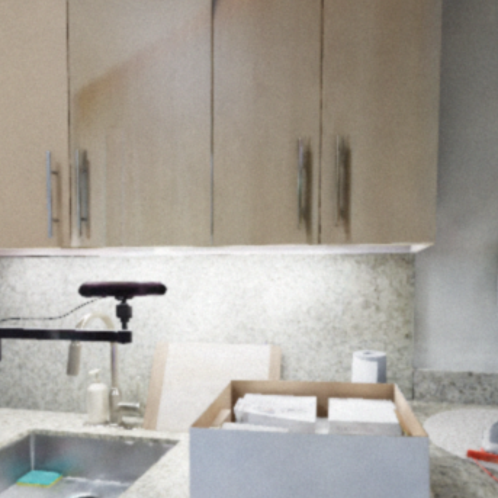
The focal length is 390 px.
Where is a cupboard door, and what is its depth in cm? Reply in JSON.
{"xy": [127, 166], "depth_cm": 106.9}
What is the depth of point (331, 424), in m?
0.78
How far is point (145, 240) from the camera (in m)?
1.07
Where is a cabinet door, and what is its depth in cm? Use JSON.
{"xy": [389, 76], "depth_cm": 93.9}
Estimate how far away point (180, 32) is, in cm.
102.5
